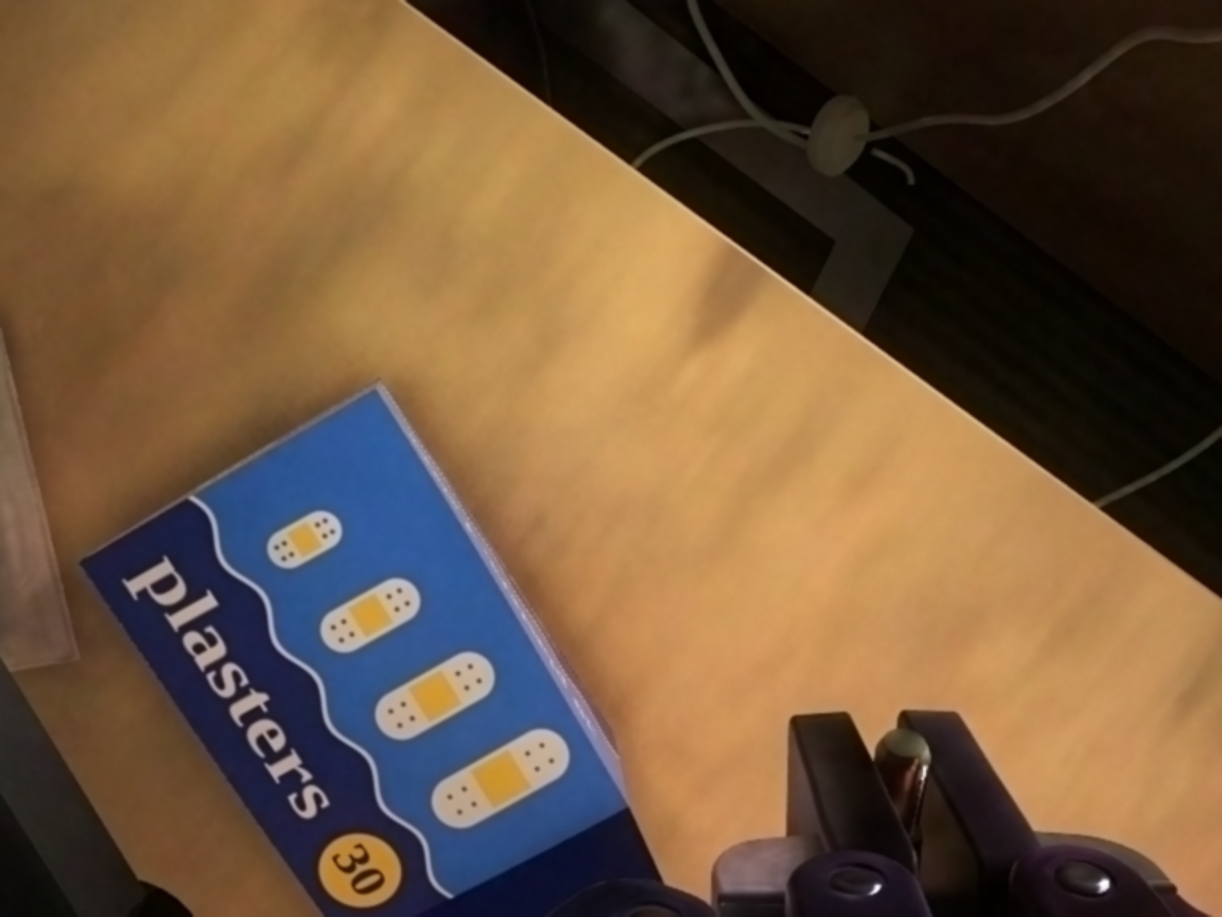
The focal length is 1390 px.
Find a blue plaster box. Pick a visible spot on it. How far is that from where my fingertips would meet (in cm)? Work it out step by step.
Where the fingertips would meet: pixel (868, 784), depth: about 16.8 cm
Blue plaster box: pixel (315, 694), depth: about 29.1 cm
Ahead = object depth - fingertip depth = 29.1 - 16.8 = 12.3 cm
Right of the fingertips: about -9.3 cm
Down from the fingertips: about 1.0 cm
Straight-line distance = sqrt(ahead^2 + right^2 + down^2) = sqrt(12.3^2 + (-9.3)^2 + 1.0^2) = 15.5 cm
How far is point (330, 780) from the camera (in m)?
0.294
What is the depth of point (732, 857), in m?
0.137
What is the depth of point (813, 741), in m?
0.156
